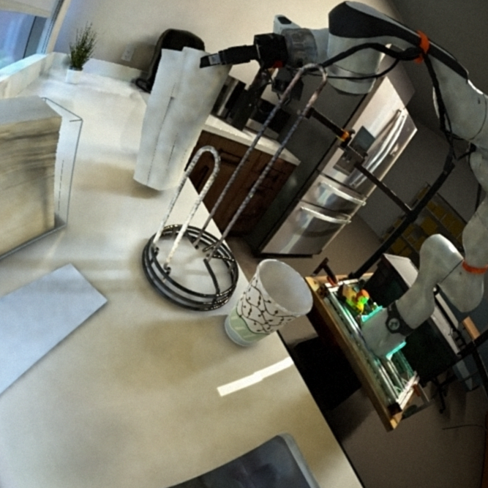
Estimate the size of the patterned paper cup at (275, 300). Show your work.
True span ≈ 12.5 cm
Edges: (249, 345), (294, 270)
Apparent span = √((294 − 249)² + (345 − 270)²) = 87 px
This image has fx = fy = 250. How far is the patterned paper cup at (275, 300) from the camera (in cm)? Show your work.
Depth = focal length × true span ÷ apparent span = 250 × 12.5 ÷ 87 = 35.9 cm
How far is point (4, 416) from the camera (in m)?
0.135
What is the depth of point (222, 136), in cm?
134.2
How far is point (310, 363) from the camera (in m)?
1.225
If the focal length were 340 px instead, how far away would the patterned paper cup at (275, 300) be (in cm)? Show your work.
Depth = focal length × true span ÷ apparent span = 340 × 12.5 ÷ 87 = 48.9 cm
